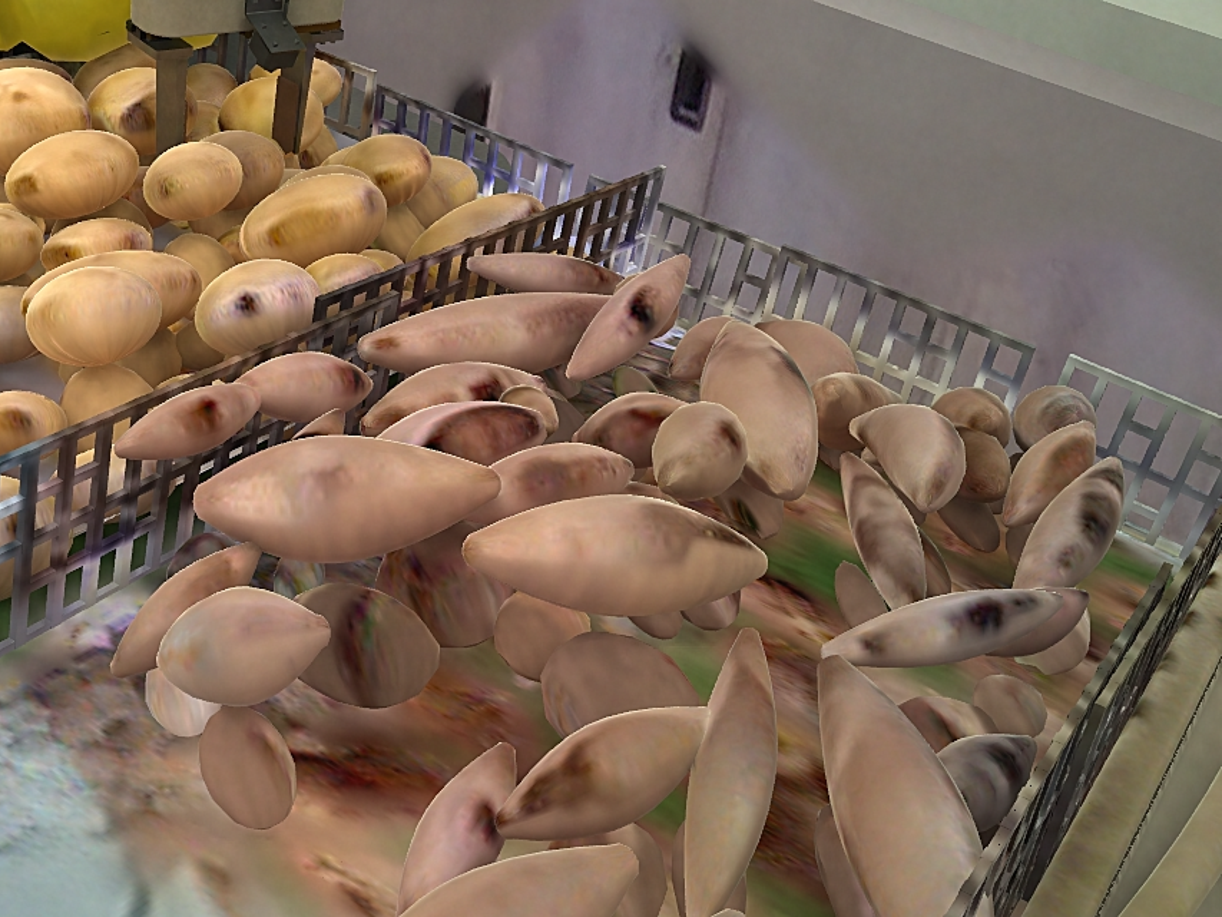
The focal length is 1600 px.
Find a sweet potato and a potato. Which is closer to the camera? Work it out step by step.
Sweet potato: at (295, 509), depth ≈ 67.4 cm
Potato: at (63, 171), depth ≈ 96.1 cm
Depths: 67.4 < 96.1
Closer to the camera: sweet potato
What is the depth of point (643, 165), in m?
2.125
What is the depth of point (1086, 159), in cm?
177.4
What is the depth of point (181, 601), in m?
0.668
